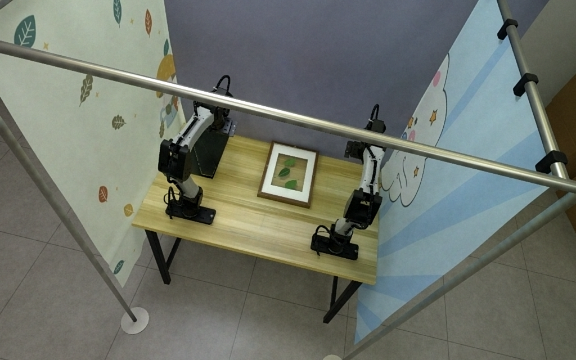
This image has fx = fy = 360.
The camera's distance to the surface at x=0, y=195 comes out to 226 cm.
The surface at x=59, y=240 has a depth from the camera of 215 cm.
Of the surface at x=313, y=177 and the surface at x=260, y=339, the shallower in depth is the surface at x=313, y=177.
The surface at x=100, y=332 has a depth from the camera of 189 cm.
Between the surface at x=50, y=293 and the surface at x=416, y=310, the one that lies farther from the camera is the surface at x=50, y=293.
